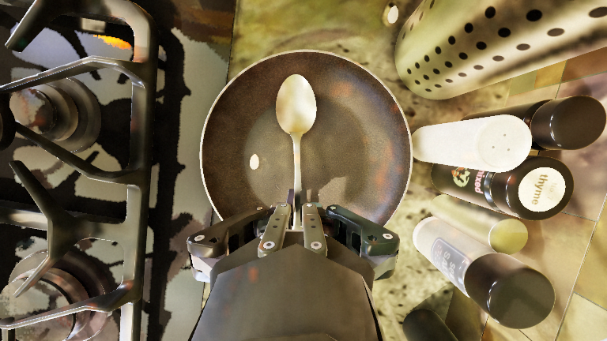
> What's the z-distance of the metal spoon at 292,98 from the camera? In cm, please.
20.5cm.
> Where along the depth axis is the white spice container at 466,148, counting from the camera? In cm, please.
14.5cm.
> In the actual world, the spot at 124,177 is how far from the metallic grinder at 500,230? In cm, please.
31.9cm.
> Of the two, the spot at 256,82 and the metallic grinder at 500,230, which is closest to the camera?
The metallic grinder at 500,230.
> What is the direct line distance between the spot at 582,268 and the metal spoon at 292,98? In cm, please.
25.5cm.
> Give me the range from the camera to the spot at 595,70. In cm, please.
15.4cm.
